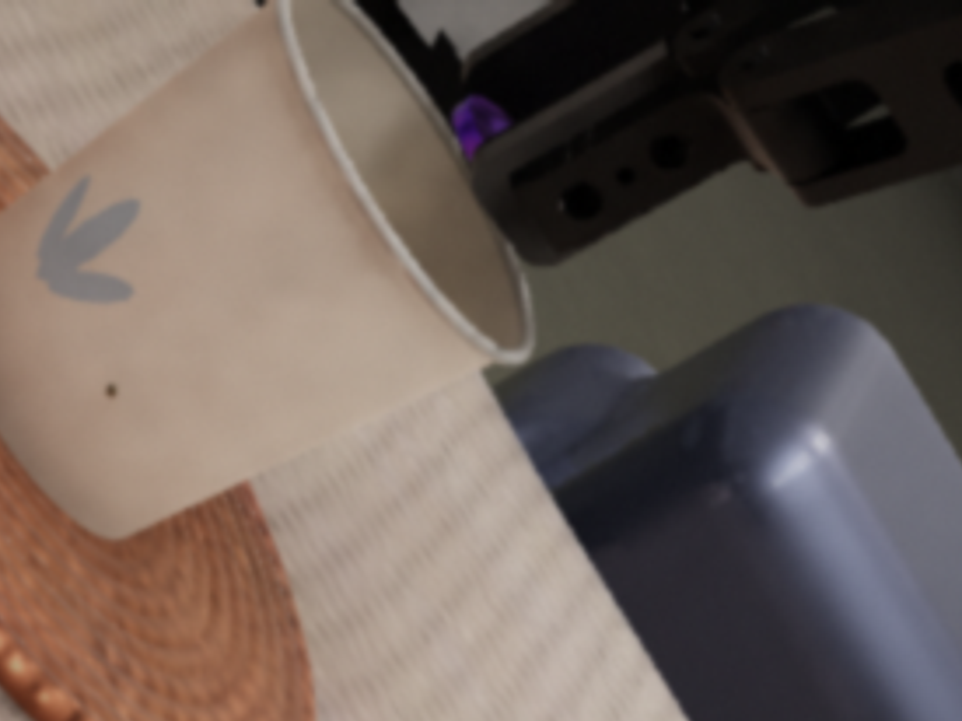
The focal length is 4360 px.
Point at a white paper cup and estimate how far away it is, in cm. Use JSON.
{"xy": [330, 267], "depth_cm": 67.2}
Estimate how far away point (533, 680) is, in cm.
91.4
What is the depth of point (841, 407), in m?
1.200
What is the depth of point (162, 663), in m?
0.709
